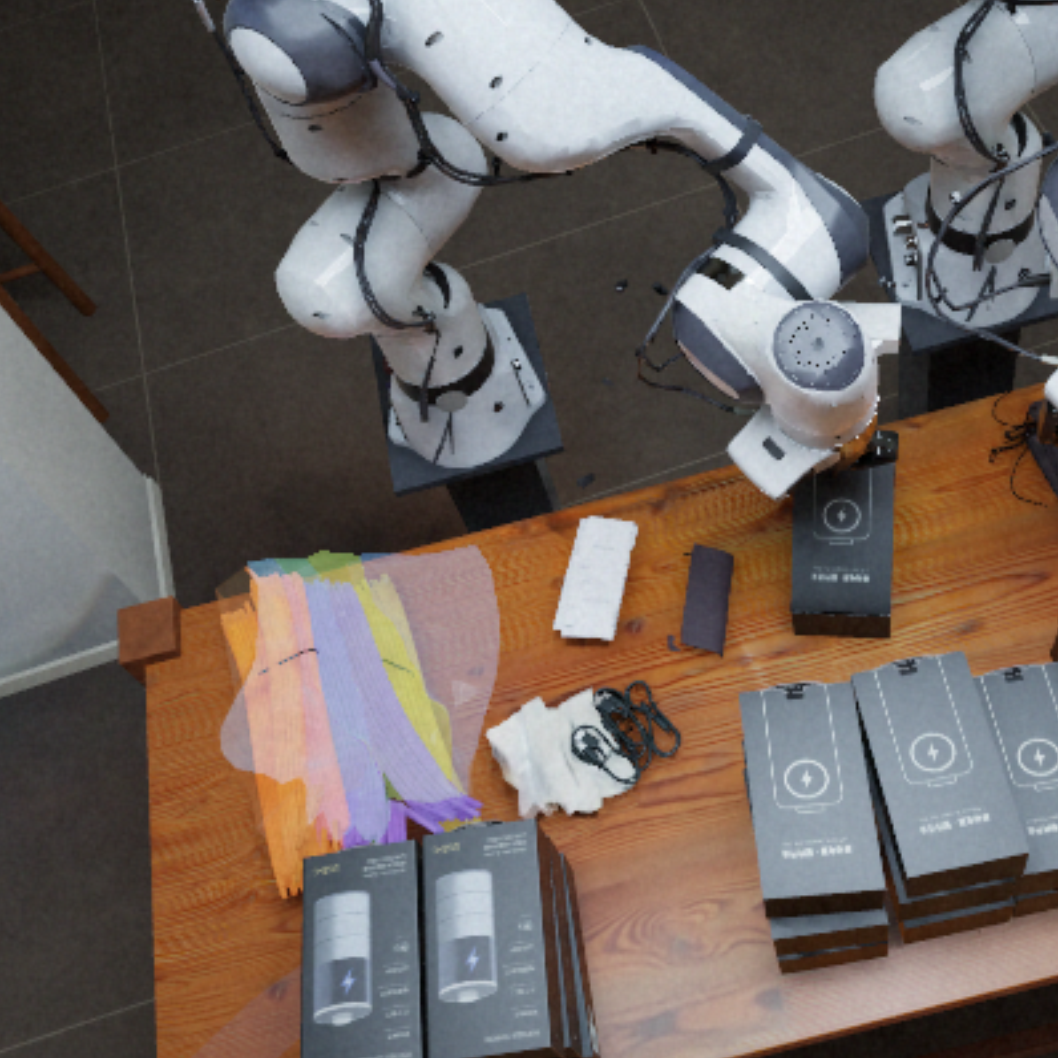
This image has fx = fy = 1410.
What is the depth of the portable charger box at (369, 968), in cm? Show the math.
Actual size ≈ 10.5 cm
Edge pixels: (300, 975), (425, 964)
Size in pixels = √((425 − 300)² + (975 − 964)²) = 125 px
Distance = focal length × actual size / size in pixels = 1410 × 10.5 / 125 = 118.4 cm
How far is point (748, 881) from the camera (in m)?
1.328
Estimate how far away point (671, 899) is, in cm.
133.1
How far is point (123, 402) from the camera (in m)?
2.705
